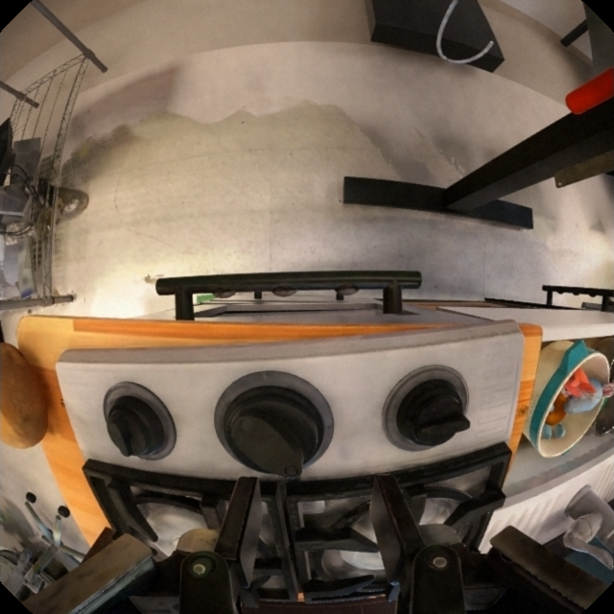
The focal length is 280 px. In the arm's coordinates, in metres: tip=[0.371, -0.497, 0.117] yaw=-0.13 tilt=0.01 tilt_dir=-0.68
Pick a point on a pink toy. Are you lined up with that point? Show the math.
Pink toy: at (571, 388)
Spot straight below the gripper: (314, 449)
Gap right in the picture ≈ 0.251 m
Gap up in the picture ≈ -0.020 m (measured in the arm's xy plane; from this camera angle, the point appears above the landing spot)
Picture right, in the arm's axes = (cos(yaw), sin(yaw)) = (cos(-0.13), sin(-0.13)) = (0.992, -0.130)
Picture up, in the arm's axes = (-sin(yaw), cos(yaw)) = (0.130, 0.992)
Move = gap right × picture right + gap up × picture up = 0.251 × (0.992, -0.130) + (-0.020) × (0.130, 0.992) = (0.246, -0.052) m
Target = tip + move = (0.371, -0.497) + (0.246, -0.052) = (0.617, -0.549) m
Distance to move = √(0.246² + (-0.052)²) = 0.251 m
Lined up (within 0.02 m)? 0.251 ≥ 0.02, so no
